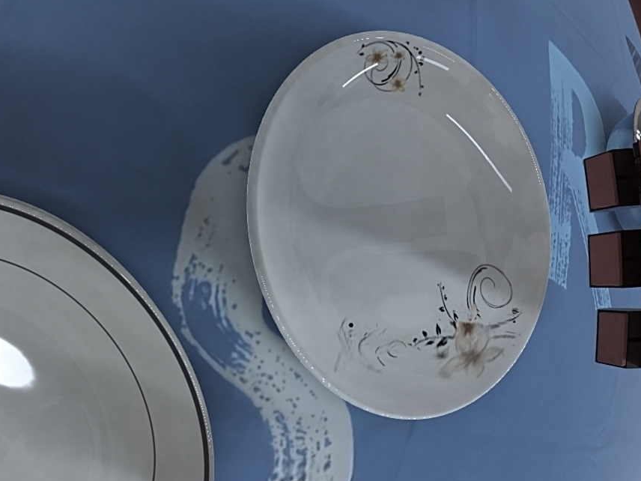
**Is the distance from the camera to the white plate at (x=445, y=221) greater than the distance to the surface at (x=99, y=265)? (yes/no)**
yes

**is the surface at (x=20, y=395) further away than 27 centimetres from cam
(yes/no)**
no

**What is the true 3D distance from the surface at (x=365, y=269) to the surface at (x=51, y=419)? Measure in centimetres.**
About 14.2 centimetres, straight-line.

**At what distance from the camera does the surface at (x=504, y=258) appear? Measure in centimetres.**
It's about 23.4 centimetres away.

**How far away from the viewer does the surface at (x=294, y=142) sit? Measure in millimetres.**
That's 180 millimetres.

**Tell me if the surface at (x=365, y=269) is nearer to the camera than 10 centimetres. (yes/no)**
no

